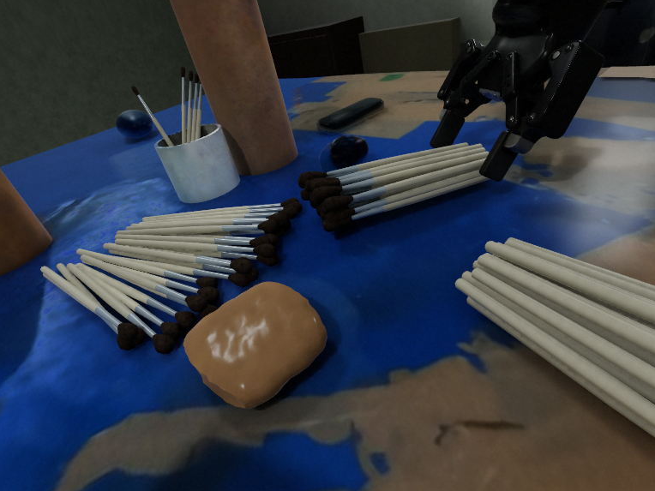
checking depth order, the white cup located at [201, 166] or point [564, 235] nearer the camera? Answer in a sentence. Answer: Of the two, the white cup located at [201, 166] and point [564, 235], the one nearest the camera is point [564, 235].
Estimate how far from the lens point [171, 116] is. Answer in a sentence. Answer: The estimated depth of point [171, 116] from the camera is 1.012 m.
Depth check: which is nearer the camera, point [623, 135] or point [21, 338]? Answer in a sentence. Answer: Between point [623, 135] and point [21, 338], the one closer to the camera is point [21, 338].
